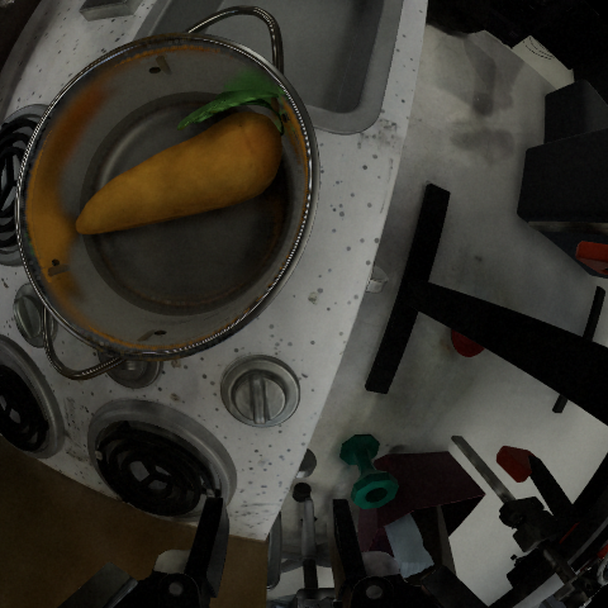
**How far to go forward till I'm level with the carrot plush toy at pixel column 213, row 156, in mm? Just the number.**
29

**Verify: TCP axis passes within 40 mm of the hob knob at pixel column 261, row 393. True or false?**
True

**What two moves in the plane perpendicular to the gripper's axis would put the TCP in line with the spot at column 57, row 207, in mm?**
111 left; 126 up

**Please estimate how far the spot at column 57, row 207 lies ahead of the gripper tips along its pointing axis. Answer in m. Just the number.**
0.038

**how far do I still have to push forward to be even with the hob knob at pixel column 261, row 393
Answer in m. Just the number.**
0.076

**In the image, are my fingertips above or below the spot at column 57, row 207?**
Below

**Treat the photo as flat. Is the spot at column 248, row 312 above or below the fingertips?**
Above

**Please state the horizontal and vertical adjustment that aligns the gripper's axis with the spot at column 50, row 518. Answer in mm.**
214 left; 125 down

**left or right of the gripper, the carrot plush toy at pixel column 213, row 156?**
left

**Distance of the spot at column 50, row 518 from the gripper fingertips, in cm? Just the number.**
25.0

